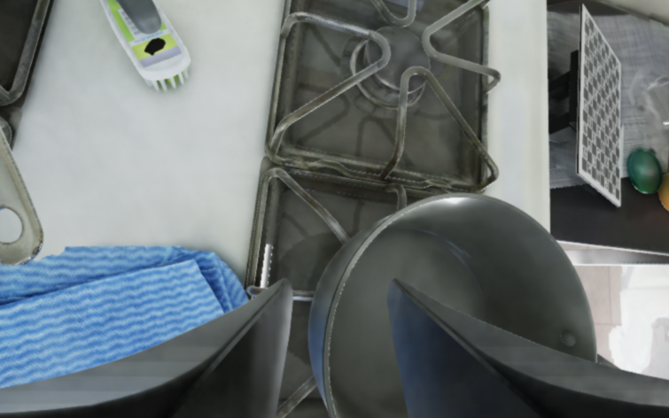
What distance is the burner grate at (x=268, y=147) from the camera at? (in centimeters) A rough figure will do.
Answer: The camera is 28 cm from the burner grate at (x=268, y=147).
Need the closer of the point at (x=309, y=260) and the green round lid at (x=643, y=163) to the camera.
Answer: The point at (x=309, y=260) is closest.
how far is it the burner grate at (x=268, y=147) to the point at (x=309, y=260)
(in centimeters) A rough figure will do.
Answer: About 10 cm apart.
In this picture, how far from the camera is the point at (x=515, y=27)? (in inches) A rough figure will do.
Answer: Close to 15 in.
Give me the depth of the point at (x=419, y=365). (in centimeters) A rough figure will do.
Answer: The point at (x=419, y=365) sits about 8 cm away.
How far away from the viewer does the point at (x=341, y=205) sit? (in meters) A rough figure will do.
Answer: Looks like 0.32 m.
